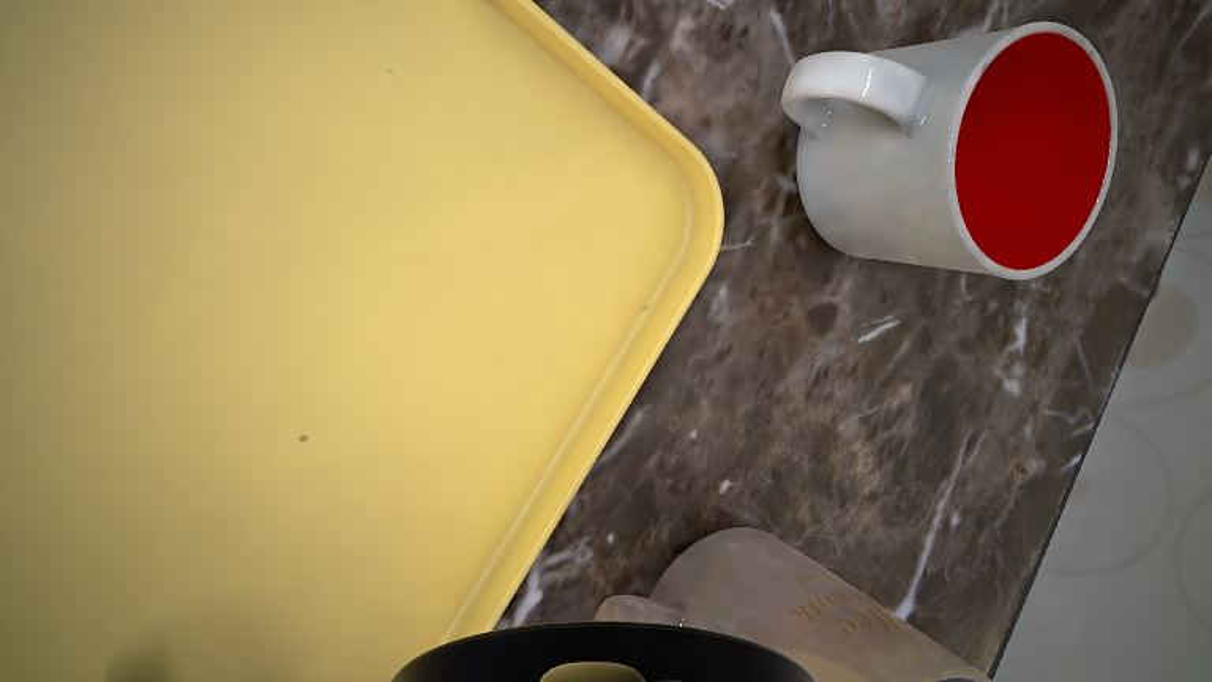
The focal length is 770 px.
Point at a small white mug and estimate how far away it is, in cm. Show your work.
Position in the image: (936, 130)
Opposite edges: (939, 41), (972, 271)
Size in the image = sqrt((972 - 939)**2 + (271 - 41)**2) = 232 px
True size ~ 8.1 cm
Distance = focal length * true size / size in the image = 770 * 8.1 / 232 = 26.9 cm
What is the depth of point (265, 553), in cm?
25.4
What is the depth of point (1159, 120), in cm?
41.9
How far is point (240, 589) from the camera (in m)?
0.253
